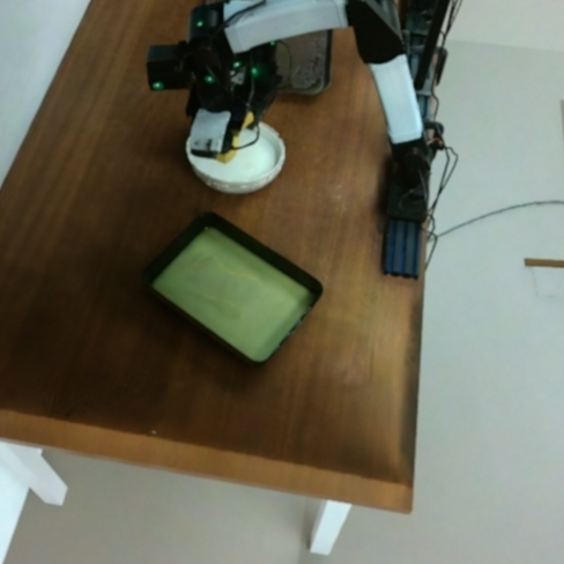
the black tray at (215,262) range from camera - 127 cm
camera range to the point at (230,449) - 112 cm
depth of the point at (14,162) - 138 cm
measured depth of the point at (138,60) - 153 cm
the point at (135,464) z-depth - 112 cm
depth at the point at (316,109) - 148 cm
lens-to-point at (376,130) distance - 145 cm
